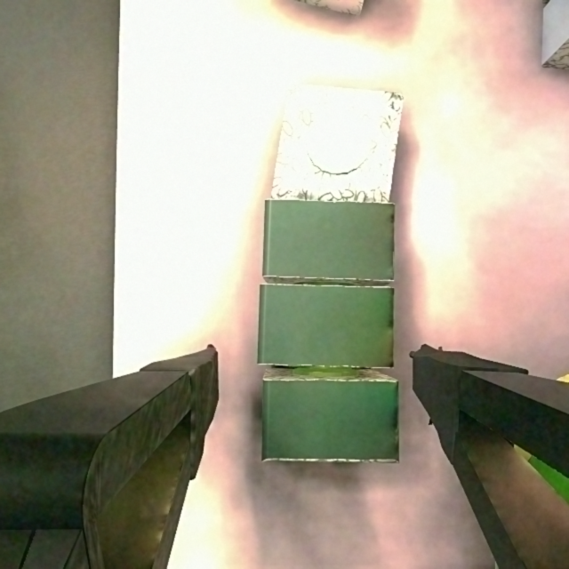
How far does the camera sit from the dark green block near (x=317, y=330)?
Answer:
~5.2 inches
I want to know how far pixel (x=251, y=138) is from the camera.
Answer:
~6.9 inches
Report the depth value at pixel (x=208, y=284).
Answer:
~6.7 inches
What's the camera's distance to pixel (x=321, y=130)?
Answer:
~6.0 inches
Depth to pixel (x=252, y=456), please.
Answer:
~6.5 inches
